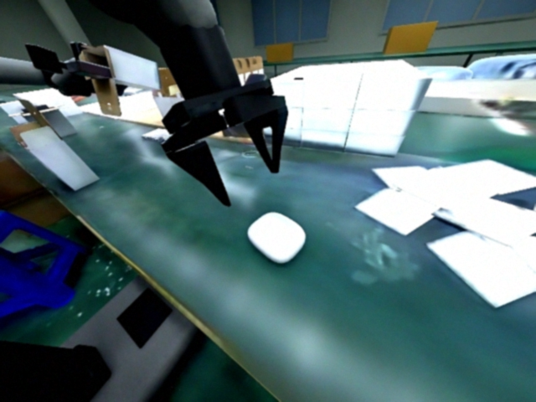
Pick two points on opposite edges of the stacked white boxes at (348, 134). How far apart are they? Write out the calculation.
Real size ≈ 9.9 cm
Endpoints: (346, 152), (351, 109)
Size in the image = sqrt((351 - 346)^2 + (152 - 109)^2) = 43 px
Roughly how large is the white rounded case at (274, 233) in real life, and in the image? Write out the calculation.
Real size ≈ 7.8 cm
Endpoints: (257, 219), (297, 253)
Size in the image = sqrt((297 - 257)^2 + (253 - 219)^2) = 52 px
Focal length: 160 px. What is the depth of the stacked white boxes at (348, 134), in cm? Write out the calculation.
Distance from the camera = focal length * real size / size in the image = 160 * 9.9 / 43 = 36.8 cm
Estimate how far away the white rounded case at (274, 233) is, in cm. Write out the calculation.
Distance from the camera = focal length * real size / size in the image = 160 * 7.8 / 52 = 24.0 cm
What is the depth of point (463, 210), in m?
0.249
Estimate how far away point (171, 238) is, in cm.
26.4
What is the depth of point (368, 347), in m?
0.153
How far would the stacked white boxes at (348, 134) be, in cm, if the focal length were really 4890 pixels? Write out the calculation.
Distance from the camera = focal length * real size / size in the image = 4890 * 9.9 / 43 = 1125.8 cm
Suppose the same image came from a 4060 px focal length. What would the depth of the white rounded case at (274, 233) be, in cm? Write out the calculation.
Distance from the camera = focal length * real size / size in the image = 4060 * 7.8 / 52 = 609.0 cm
